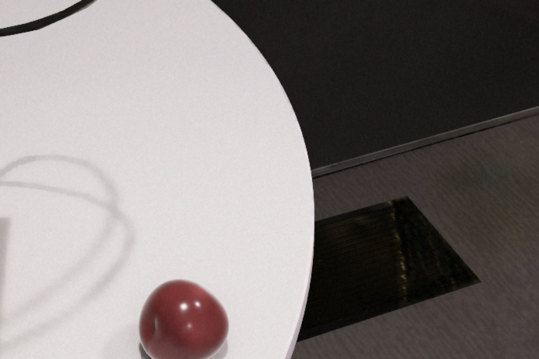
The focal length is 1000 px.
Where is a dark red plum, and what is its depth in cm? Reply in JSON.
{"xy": [174, 308], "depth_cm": 58.1}
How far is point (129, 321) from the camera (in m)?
0.64
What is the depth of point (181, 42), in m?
0.88
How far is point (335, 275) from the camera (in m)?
1.75
